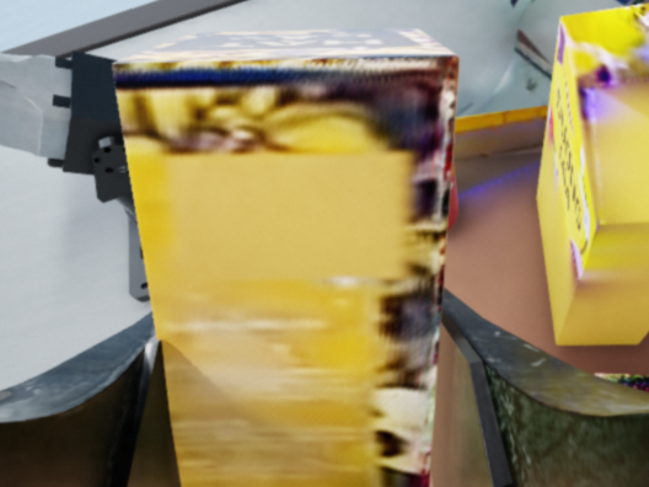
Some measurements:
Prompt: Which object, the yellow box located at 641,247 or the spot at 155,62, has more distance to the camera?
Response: When the yellow box located at 641,247 and the spot at 155,62 are compared by camera distance, the farther is the yellow box located at 641,247.

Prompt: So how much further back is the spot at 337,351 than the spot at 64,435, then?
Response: The depth offset of the spot at 337,351 relative to the spot at 64,435 is 1.2 inches.

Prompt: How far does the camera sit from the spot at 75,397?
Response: The distance from the camera to the spot at 75,397 is 3.0 inches.

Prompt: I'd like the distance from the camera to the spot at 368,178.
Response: In this image, the depth of the spot at 368,178 is roughly 3.4 inches.

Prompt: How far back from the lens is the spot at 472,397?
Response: Looking through the camera, the spot at 472,397 is about 3.6 inches away.

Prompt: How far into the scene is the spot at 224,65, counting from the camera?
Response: The distance from the camera to the spot at 224,65 is 3.1 inches.

